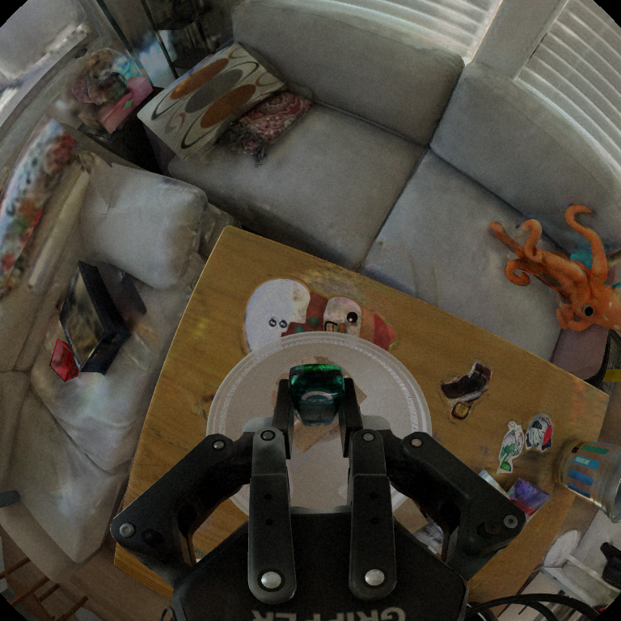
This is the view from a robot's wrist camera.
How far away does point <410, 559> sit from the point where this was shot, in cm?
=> about 5.6 cm
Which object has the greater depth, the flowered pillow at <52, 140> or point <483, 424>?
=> the flowered pillow at <52, 140>
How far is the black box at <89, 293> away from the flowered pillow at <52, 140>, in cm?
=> about 56.7 cm
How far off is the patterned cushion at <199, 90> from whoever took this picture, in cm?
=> about 72.7 cm
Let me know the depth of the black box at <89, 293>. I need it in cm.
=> about 78.2 cm
